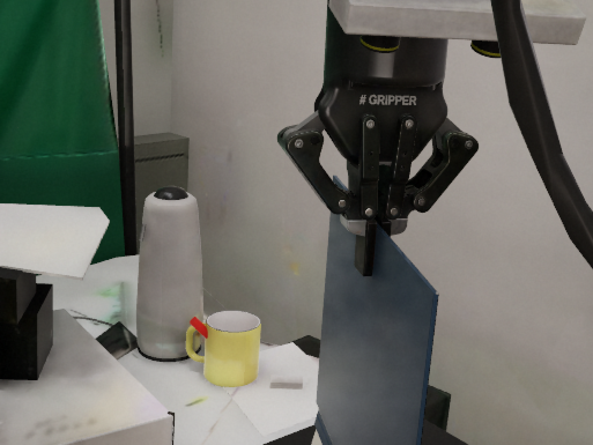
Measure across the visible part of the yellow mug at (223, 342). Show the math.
True size ~ 11.6 cm
Endpoints: (223, 310), (223, 386)
Size in the image = 386 - 310 = 76 px
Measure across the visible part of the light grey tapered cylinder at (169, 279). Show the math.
True size ~ 27.4 cm
Endpoints: (169, 186), (169, 361)
Size in the image = 361 - 186 = 175 px
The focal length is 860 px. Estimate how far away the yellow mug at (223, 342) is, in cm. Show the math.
Depth = focal length * true size / size in the image = 860 * 11.6 / 76 = 131.3 cm
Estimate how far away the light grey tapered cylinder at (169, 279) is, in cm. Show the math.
Depth = focal length * true size / size in the image = 860 * 27.4 / 175 = 134.7 cm
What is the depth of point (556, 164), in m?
0.203
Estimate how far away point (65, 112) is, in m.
1.603
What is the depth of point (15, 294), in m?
0.967
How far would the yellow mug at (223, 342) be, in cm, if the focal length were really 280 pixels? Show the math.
Depth = focal length * true size / size in the image = 280 * 11.6 / 76 = 42.7 cm
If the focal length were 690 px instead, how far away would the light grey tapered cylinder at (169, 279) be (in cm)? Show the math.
Depth = focal length * true size / size in the image = 690 * 27.4 / 175 = 108.0 cm
